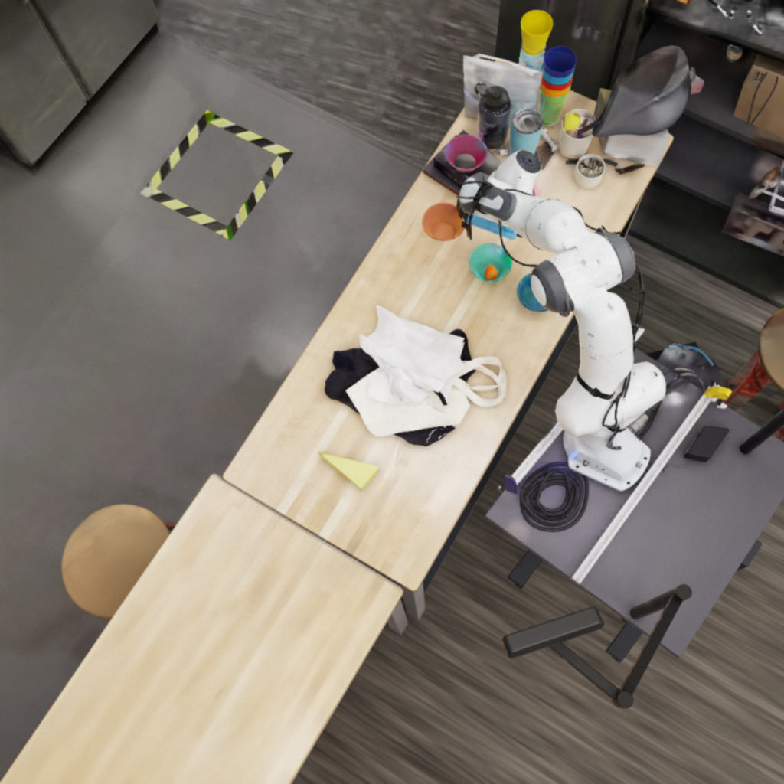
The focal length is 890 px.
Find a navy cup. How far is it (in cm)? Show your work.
Pixel: (561, 63)
Edge pixels: (543, 62), (576, 62)
Apparent span = 576 − 543 = 33 px
Real span ≈ 9.1 cm
Distance from the camera = focal length × real span ÷ apparent span = 890 × 9.1 ÷ 33 = 245.4 cm
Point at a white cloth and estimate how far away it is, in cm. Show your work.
Pixel: (430, 370)
Edge pixels: (361, 346), (453, 381)
Apparent span = √((453 − 361)² + (381 − 346)²) = 98 px
Real span ≈ 26.1 cm
Distance from the camera = focal length × real span ÷ apparent span = 890 × 26.1 ÷ 98 = 237.0 cm
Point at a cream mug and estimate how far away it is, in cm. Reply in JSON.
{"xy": [577, 146], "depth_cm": 254.9}
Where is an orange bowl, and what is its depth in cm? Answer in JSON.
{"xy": [439, 229], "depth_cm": 248.4}
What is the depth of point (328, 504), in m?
2.32
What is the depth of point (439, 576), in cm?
323.5
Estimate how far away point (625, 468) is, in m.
2.21
